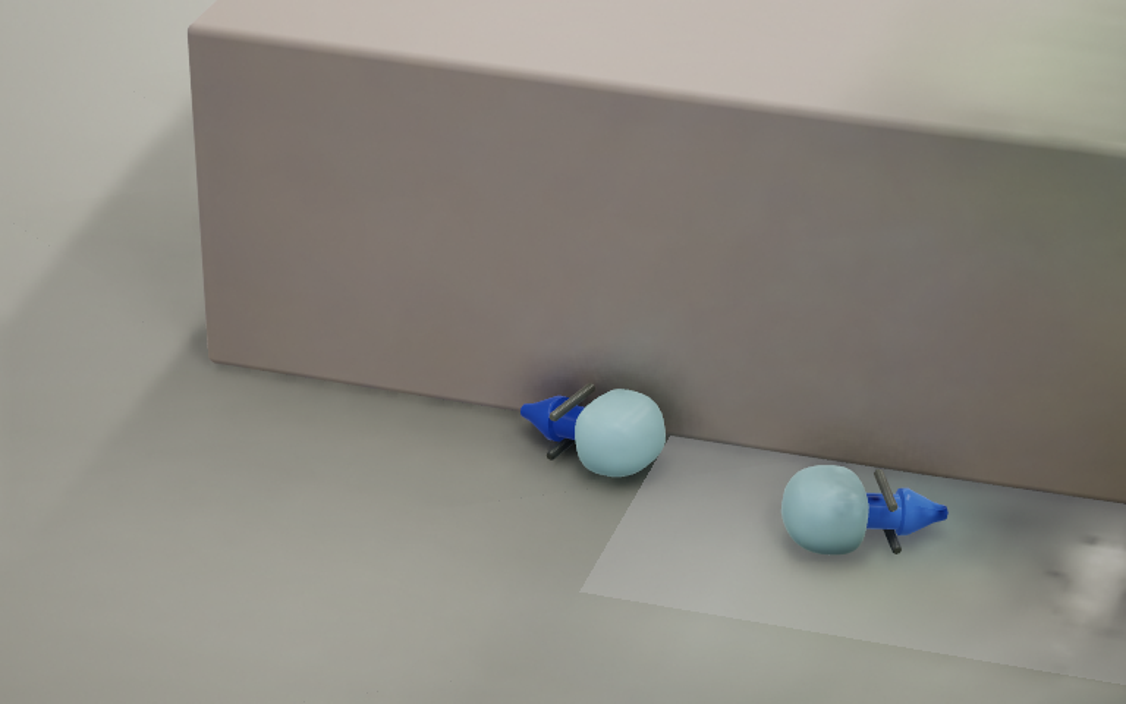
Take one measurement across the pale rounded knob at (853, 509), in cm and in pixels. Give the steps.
Actual span ≈ 2.4 cm
Edge pixels: (781, 509), (946, 509)
Apparent span = 946 − 781 = 165 px
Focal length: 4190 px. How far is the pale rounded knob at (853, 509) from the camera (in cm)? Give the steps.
Depth = focal length × actual span ÷ apparent span = 4190 × 2.4 ÷ 165 = 60.9 cm
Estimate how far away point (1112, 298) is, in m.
0.587
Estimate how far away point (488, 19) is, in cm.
61.3
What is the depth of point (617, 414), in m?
0.608
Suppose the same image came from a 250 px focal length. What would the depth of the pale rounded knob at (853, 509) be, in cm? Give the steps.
Depth = focal length × actual span ÷ apparent span = 250 × 2.4 ÷ 165 = 3.6 cm
